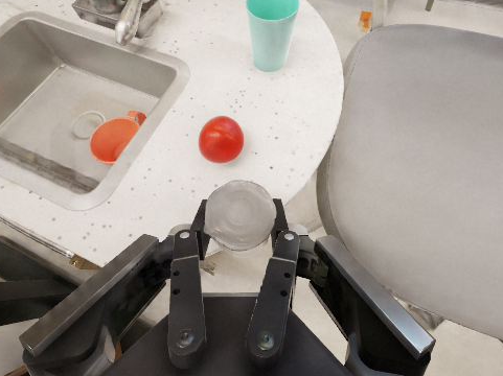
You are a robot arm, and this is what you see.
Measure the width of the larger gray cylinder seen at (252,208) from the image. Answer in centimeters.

4.2 cm

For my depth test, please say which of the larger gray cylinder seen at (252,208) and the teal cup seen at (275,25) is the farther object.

the teal cup

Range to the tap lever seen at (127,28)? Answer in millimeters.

262 mm

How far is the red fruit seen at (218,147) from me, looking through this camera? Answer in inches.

7.9 in

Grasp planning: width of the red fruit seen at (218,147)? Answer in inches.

1.5 in

